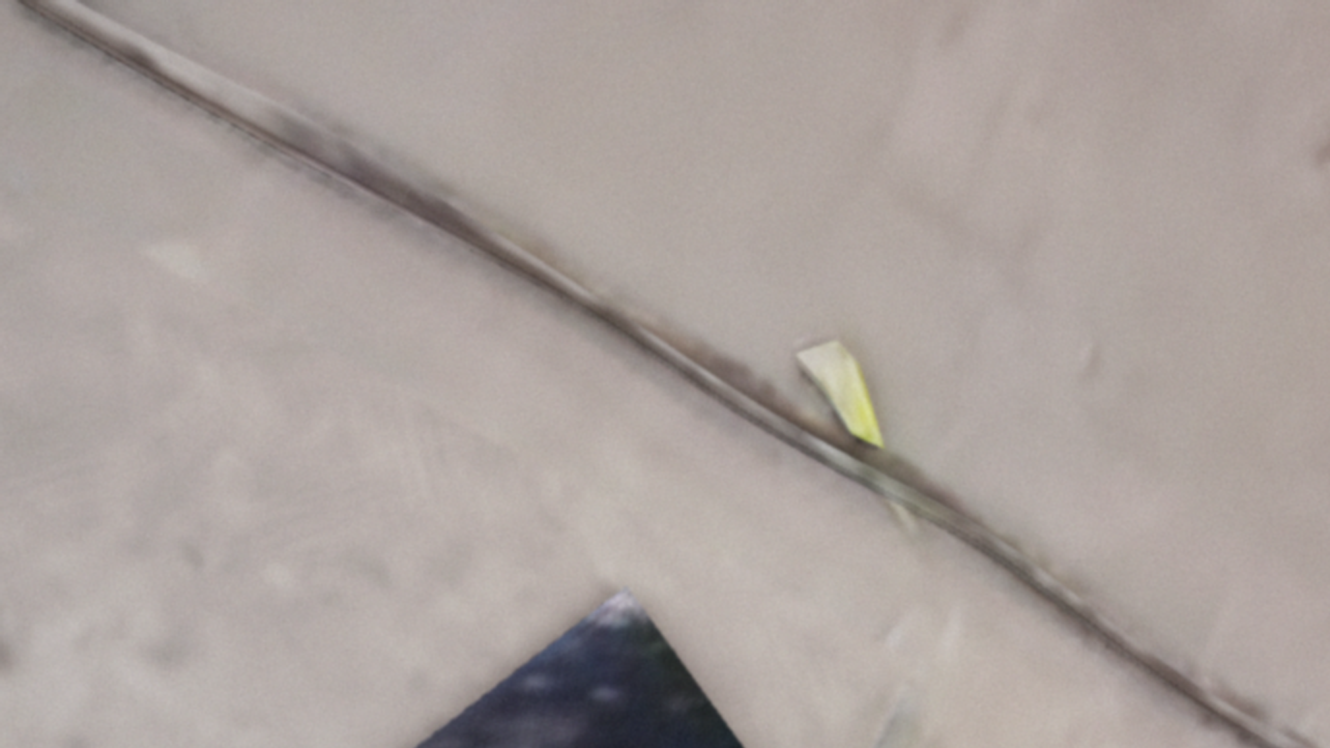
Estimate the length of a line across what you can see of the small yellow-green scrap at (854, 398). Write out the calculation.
Physical size ≈ 3.1 cm
Edges: (815, 346), (879, 432)
Size in the image = √((879 - 815)² + (432 - 346)²) = 107 px
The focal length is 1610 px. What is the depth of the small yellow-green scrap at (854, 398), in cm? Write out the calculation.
Depth = focal length × physical size / size in the image = 1610 × 3.1 / 107 = 46.6 cm
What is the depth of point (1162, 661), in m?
0.465
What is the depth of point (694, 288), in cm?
47.6
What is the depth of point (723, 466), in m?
0.464
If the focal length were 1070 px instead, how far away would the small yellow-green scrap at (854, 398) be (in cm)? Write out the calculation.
Depth = focal length × physical size / size in the image = 1070 × 3.1 / 107 = 31.0 cm
